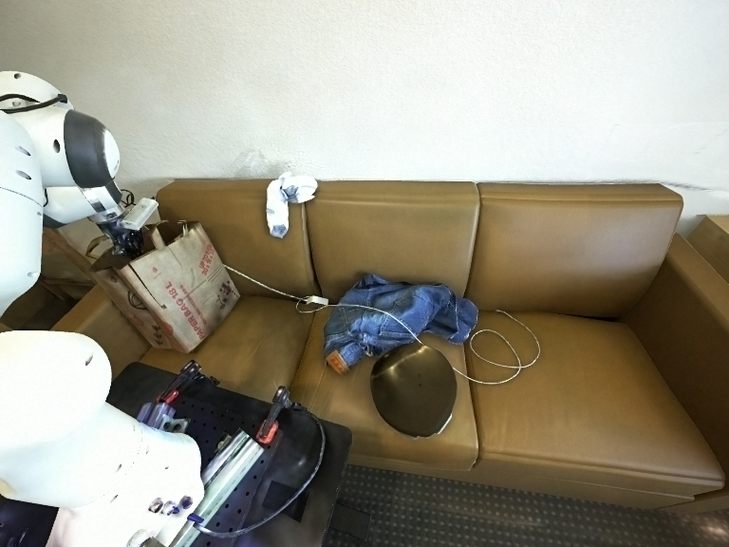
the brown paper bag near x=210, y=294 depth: 1090 mm
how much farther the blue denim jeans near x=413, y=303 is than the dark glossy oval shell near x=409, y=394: 157 mm
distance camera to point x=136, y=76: 939 mm
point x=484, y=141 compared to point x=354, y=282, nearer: point x=484, y=141
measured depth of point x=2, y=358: 236 mm
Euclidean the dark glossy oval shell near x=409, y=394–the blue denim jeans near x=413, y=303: 291 mm
